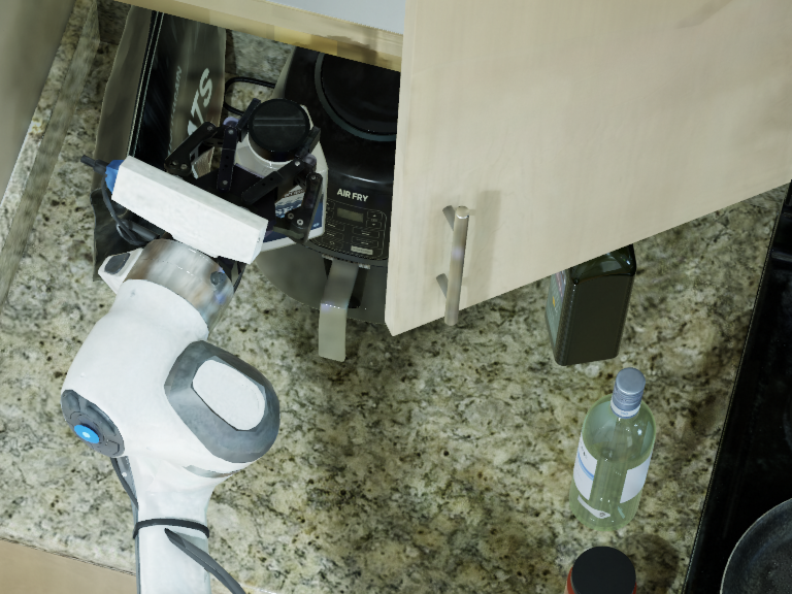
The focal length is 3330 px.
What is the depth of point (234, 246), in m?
2.78
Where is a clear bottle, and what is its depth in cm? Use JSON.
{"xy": [604, 435], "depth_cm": 337.0}
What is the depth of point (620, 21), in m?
2.65
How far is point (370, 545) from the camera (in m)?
3.55
